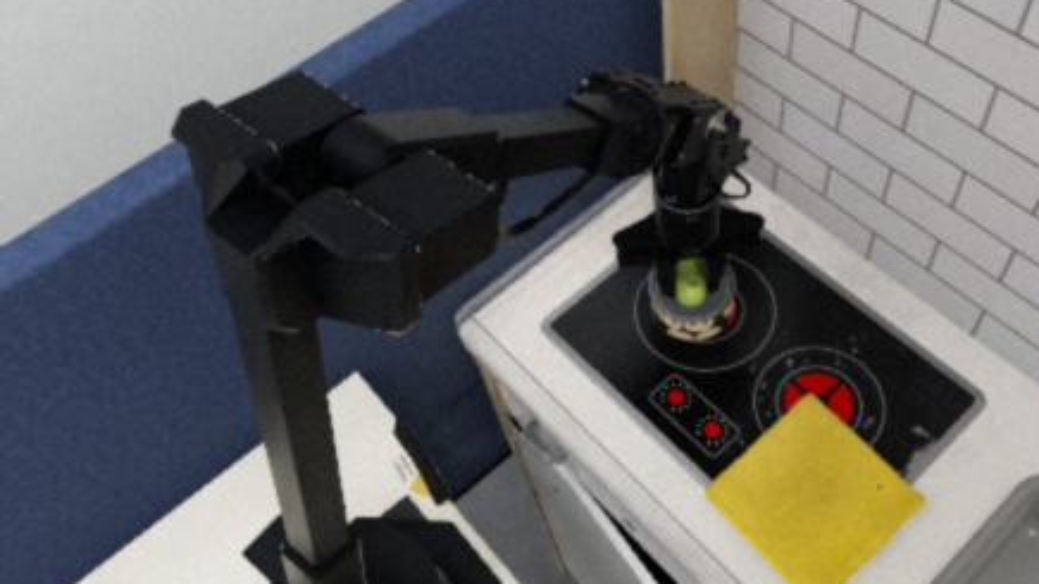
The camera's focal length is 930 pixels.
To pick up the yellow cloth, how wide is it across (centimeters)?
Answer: 10.8
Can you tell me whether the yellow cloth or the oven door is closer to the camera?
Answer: yellow cloth
